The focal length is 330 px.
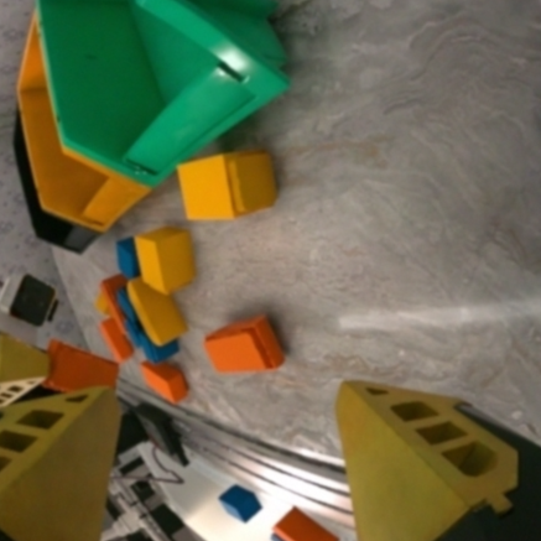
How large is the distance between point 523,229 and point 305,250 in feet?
0.358

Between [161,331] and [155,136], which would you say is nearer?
[155,136]

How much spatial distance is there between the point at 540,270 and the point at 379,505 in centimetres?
10.3

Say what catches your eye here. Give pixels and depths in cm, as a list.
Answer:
- black container (50, 230): 33.4 cm
- orange toy brick (62, 374): 17.0 cm
- yellow toy brick (223, 187): 15.1 cm
- green container (207, 42): 9.5 cm

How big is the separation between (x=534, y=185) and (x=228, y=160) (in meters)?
0.133

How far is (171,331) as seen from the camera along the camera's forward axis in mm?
277

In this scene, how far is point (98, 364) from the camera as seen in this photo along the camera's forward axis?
200mm

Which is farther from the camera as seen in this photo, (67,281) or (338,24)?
(67,281)

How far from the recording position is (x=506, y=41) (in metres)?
0.076

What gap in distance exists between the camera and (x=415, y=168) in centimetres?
12.1

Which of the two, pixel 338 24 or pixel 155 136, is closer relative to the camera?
pixel 338 24

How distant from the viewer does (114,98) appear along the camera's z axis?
0.561 feet

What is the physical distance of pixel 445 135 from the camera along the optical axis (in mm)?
108

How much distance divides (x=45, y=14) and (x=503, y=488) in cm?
30.3

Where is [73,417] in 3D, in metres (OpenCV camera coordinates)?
(-0.045, 0.035, 0.061)

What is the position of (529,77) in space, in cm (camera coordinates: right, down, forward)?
(9.6, -6.6, 7.7)

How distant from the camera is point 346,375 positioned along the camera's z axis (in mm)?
184

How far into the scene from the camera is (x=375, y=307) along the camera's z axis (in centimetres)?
15.7
